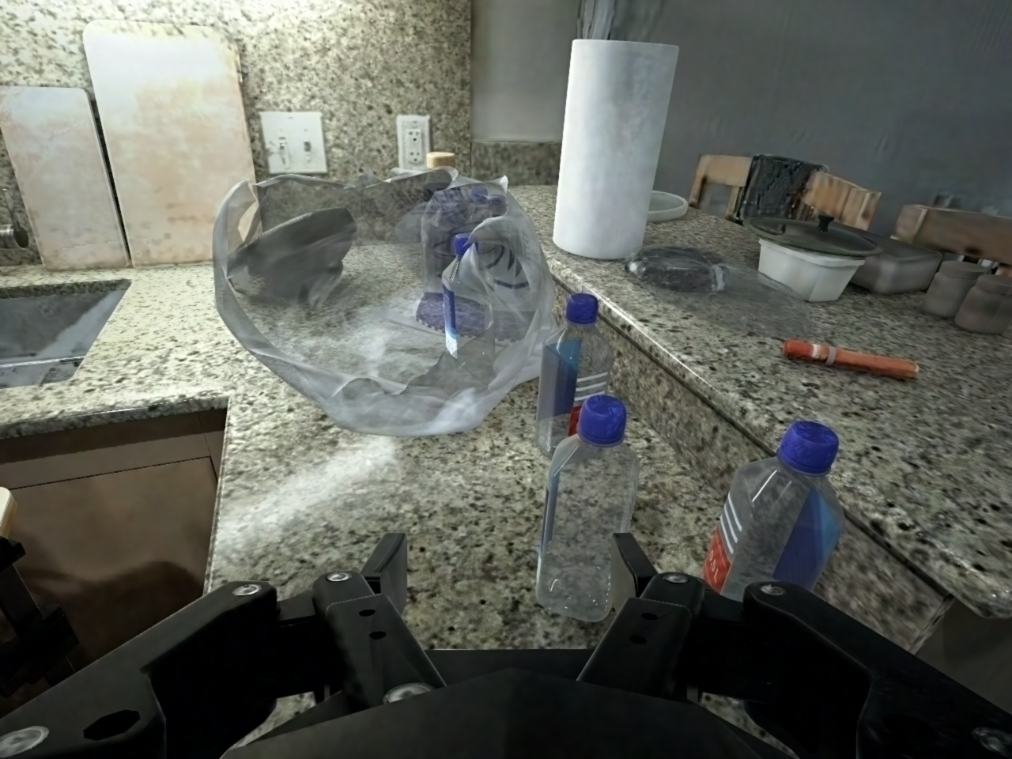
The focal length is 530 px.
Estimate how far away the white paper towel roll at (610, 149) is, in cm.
77.9
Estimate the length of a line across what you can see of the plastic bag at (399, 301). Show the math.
Real size ~ 33.5 cm
Edges: (219, 315), (554, 289)
Size in the image = sqrt((554 - 219)**2 + (315 - 289)**2) = 336 px
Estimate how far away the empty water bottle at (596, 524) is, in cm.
36.4
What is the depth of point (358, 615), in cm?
9.3
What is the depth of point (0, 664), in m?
0.444
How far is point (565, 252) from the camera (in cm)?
85.7
